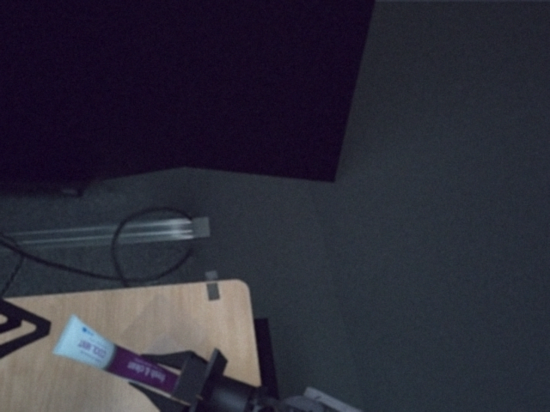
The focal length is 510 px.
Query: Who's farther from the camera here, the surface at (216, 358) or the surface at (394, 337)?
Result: the surface at (394, 337)
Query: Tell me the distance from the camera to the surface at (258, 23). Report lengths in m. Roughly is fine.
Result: 1.5 meters
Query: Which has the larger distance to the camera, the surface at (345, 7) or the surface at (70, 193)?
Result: the surface at (70, 193)
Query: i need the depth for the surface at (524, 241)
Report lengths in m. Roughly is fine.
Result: 1.9 meters
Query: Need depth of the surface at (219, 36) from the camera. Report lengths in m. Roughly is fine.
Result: 1.6 meters
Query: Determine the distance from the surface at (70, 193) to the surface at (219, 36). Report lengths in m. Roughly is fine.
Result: 0.8 meters
